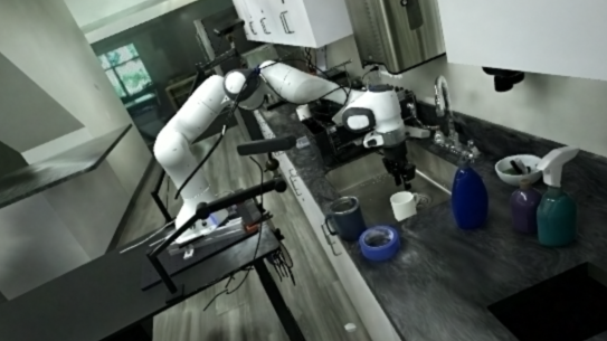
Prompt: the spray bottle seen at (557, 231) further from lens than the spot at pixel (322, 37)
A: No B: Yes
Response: A

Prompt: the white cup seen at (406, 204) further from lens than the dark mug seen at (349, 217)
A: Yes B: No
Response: A

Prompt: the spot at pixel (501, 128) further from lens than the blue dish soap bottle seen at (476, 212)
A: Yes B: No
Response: A

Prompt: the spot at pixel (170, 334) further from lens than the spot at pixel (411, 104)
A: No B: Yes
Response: B

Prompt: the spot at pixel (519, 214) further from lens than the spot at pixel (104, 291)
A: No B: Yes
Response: A

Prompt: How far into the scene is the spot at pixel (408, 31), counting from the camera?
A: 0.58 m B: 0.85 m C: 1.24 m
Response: C

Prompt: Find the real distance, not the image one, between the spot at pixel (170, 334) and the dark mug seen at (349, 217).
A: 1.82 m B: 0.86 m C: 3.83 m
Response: A

